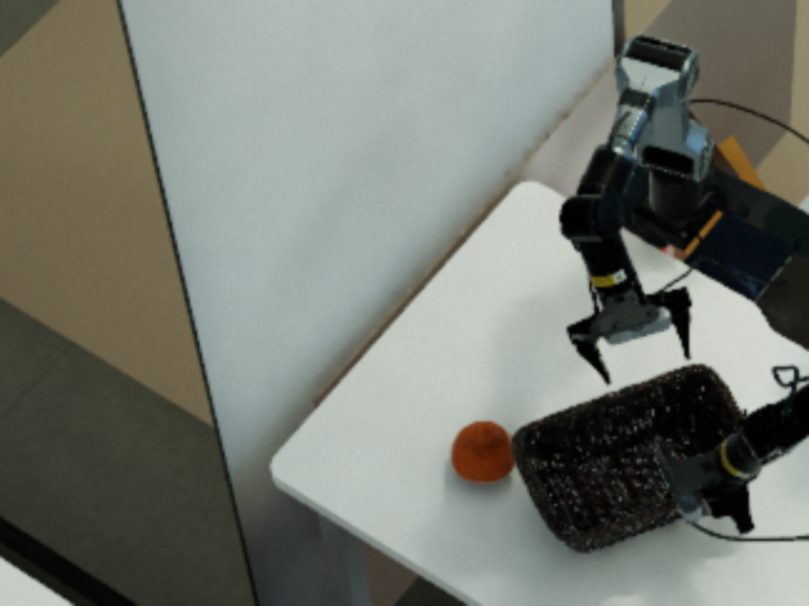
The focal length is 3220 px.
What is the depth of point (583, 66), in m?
4.774
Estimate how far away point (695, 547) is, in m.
4.272
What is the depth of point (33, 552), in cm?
506.5
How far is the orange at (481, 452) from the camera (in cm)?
441.5
